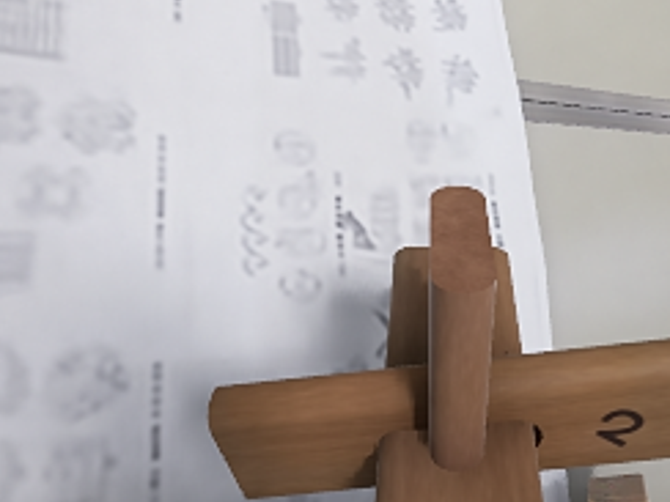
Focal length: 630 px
How far is pixel column 1, row 198 away from pixel column 336, row 45? In inches, please. Round it. Answer: 5 in
Please tell me the depth of pixel column 385, row 473 as seen from the camera. In inches, please. Round it. Answer: 4 in
depth from camera for pixel column 303, row 371
In inches, please. Round it. Answer: 8 in
am i right that pixel column 336, row 45 is further from camera than pixel column 1, row 418
True or false? Answer: true
Does pixel column 1, row 198 lie farther from the camera than pixel column 363, row 385? True or false? Answer: true
How far away does pixel column 484, row 1 sit from the point where this was shot? In inches, please. Round it. Answer: 11 in
